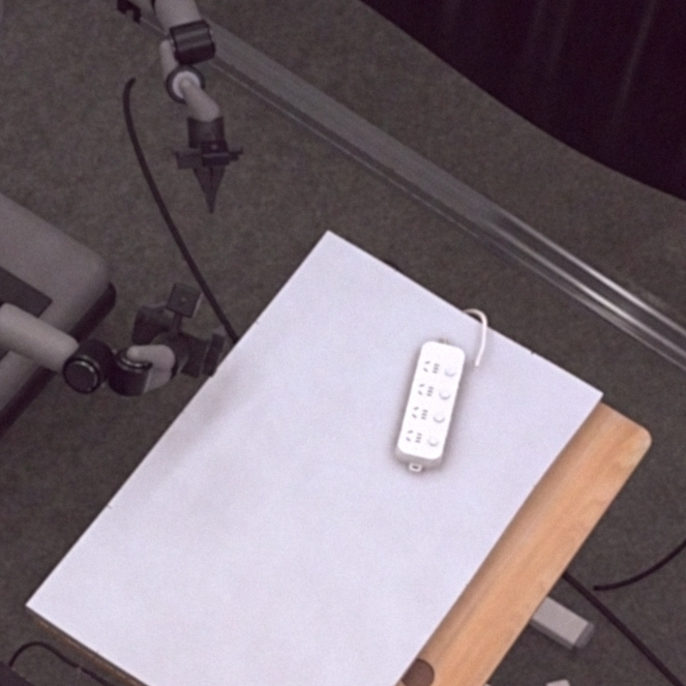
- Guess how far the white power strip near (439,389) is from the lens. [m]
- approx. 4.5m
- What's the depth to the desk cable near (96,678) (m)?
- approx. 4.2m
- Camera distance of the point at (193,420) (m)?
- approx. 4.5m
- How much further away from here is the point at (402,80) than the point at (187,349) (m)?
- approx. 1.3m
